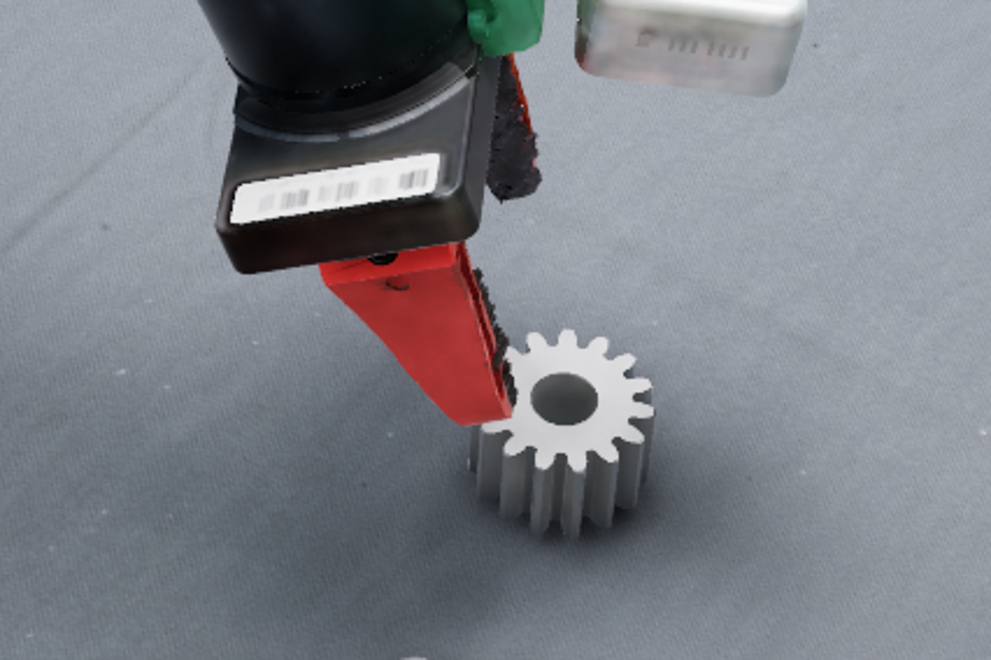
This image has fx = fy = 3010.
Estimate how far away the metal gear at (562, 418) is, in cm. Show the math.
Actual span ≈ 4.4 cm
Edges: (550, 520), (574, 330)
Span in pixels = √((574 - 550)² + (520 - 330)²) = 192 px
Distance from the camera = focal length · actual span / span in pixels = 3010 · 4.4 / 192 = 69.0 cm
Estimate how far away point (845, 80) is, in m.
0.809
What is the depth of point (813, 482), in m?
0.714
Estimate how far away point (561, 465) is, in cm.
68.6
